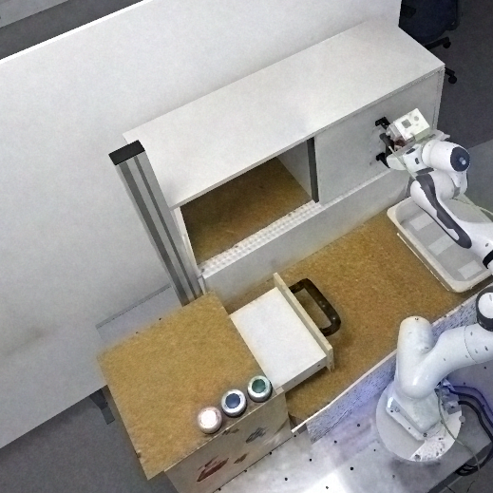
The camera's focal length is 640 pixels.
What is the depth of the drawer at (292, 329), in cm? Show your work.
Physical span ≈ 31.2 cm
Edge pixels: (268, 291), (318, 370)
Span in pixels = √((318 − 268)² + (370 − 291)²) = 93 px
Depth = focal length × physical span / span in pixels = 640 × 31.2 / 93 = 214.7 cm
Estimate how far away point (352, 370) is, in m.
2.080
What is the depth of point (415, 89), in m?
2.077
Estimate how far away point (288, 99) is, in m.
2.010
